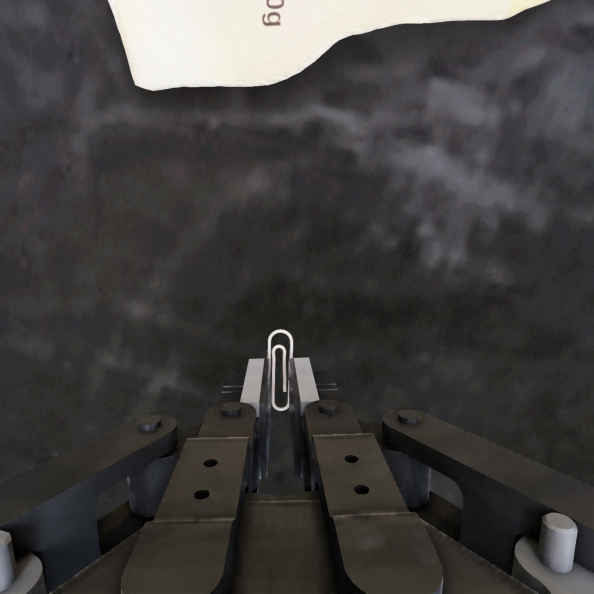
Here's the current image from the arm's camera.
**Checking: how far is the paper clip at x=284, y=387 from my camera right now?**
About 159 millimeters.

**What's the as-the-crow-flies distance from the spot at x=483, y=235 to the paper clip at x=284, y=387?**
About 95 millimeters.

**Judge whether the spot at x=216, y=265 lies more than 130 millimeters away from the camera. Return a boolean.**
True

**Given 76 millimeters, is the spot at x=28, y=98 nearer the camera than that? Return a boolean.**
False

